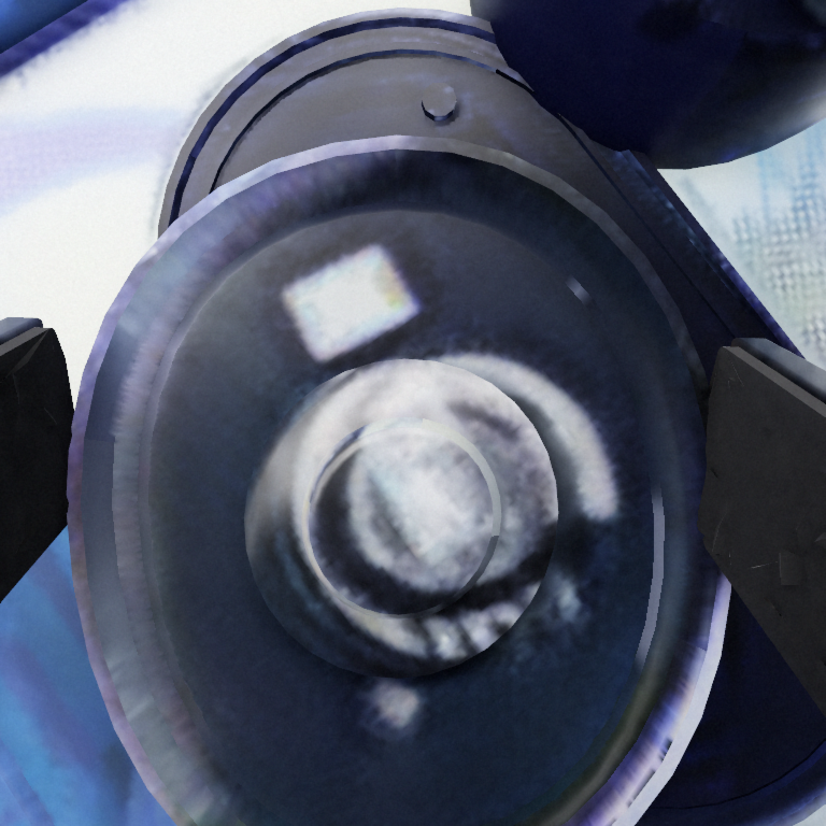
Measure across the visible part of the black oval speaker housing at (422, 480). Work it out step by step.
Physical size ≈ 8.0 cm
Endpoints: (66, 480), (704, 480)
Size in the image = 704 - 66 = 638 px
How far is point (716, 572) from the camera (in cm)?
7.8
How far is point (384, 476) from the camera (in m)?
0.07
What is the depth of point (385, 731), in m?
0.08
